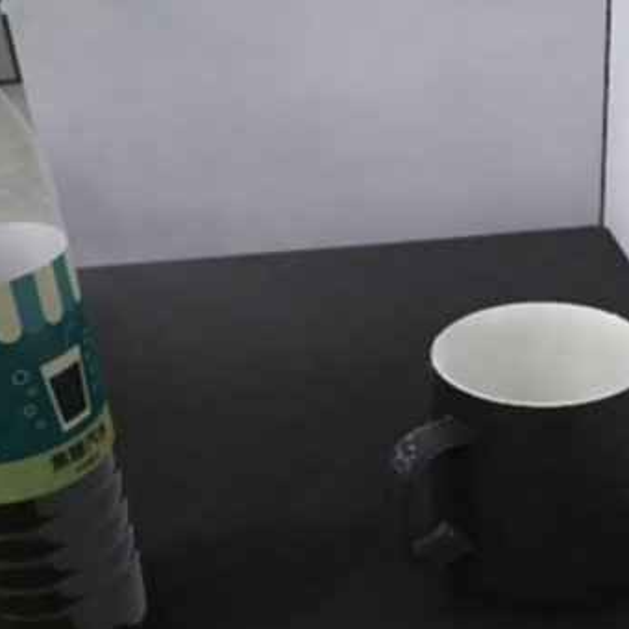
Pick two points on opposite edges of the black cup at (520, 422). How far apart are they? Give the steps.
Physical size ≈ 12.1 cm
Endpoints: (520, 303), (520, 606)
Size in pixels = 606 − 303 = 303 px
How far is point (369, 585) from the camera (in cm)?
38.9
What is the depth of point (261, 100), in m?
0.70
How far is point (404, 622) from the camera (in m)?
0.37
